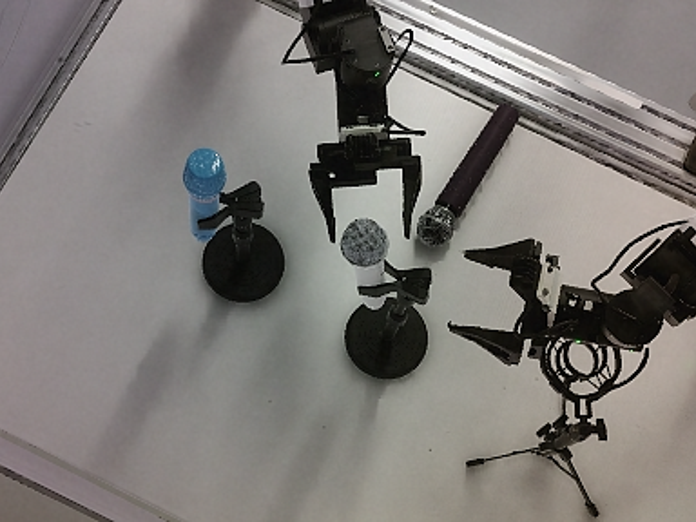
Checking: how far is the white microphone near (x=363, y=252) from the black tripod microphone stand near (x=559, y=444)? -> About 0.42 metres.
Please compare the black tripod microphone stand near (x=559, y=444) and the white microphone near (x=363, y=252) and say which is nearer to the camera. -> The white microphone.
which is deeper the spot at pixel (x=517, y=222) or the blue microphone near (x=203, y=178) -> The spot at pixel (x=517, y=222).
